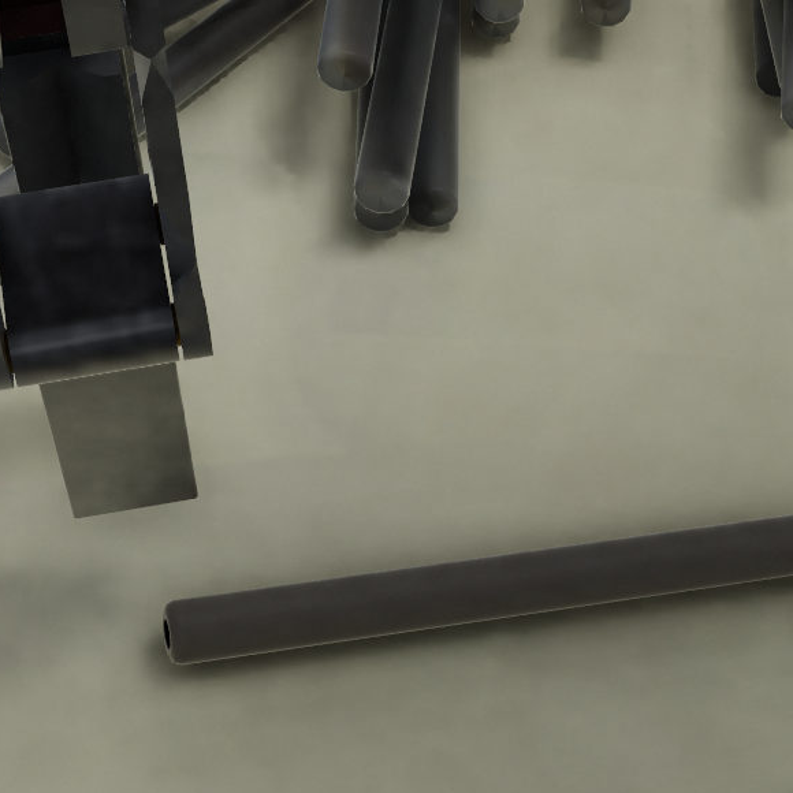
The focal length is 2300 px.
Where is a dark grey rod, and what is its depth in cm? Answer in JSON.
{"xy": [714, 561], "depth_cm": 40.5}
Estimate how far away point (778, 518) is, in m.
0.41
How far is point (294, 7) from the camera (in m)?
0.50
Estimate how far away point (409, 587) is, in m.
0.39
